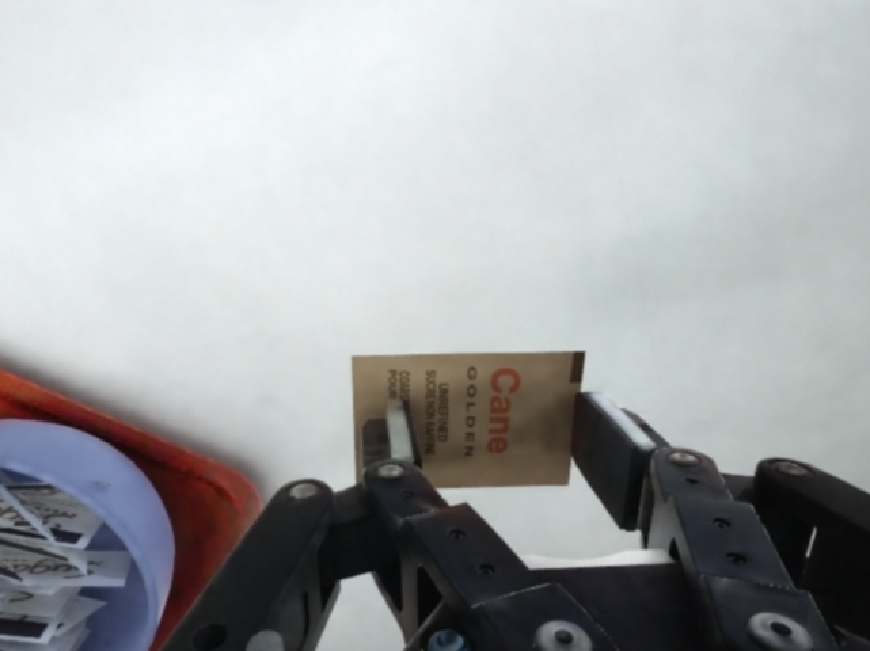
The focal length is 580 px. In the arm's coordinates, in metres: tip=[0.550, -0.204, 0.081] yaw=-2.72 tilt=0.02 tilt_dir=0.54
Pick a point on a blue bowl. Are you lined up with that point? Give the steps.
Blue bowl: pixel (12, 554)
Spot straight below the gripper: (433, 315)
Gap right in the image ~ -0.200 m
Gap up in the image ~ -0.086 m
Image right, in the arm's axes = (cos(yaw), sin(yaw)) = (cos(-2.72), sin(-2.72)) = (-0.912, -0.409)
Image up, in the arm's axes = (-sin(yaw), cos(yaw)) = (0.409, -0.912)
Move = gap right * image right + gap up * image up = -0.200 * (-0.912, -0.409) + (-0.086) * (0.409, -0.912) = (0.147, 0.160) m
Target = tip + move = (0.550, -0.204) + (0.147, 0.160) = (0.697, -0.044) m
Distance to move = sqrt(0.147**2 + 0.160**2) = 0.217 m
Lined up (within 0.02 m)? 0.217 >= 0.02, so no
